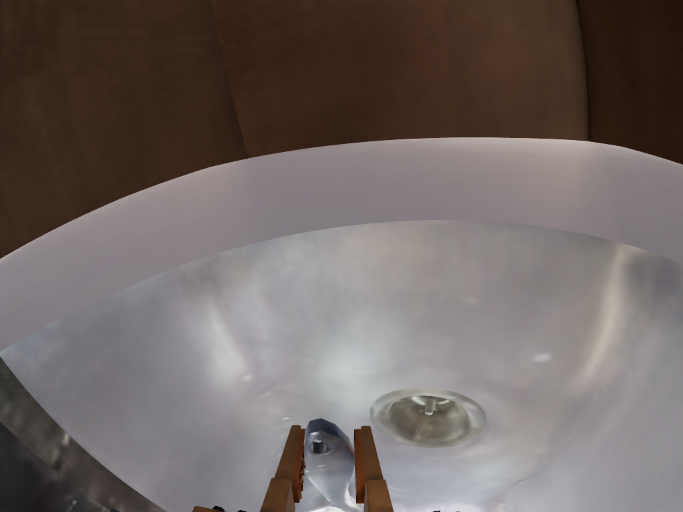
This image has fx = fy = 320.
[request] From this vantage point, how far off is pixel (626,113)?
[reply] around 186mm
[request] Pixel (629,91) or pixel (302,146): which one is nearer the camera?
[reply] pixel (629,91)
[request] depth from camera for pixel (50,66)
[reply] around 151mm
[request] How far does pixel (461,97) lie from the point of view of this shot?
[reply] around 312mm
[request] What distance separates pixel (629,91) from pixel (626,113)?
[reply] around 22mm
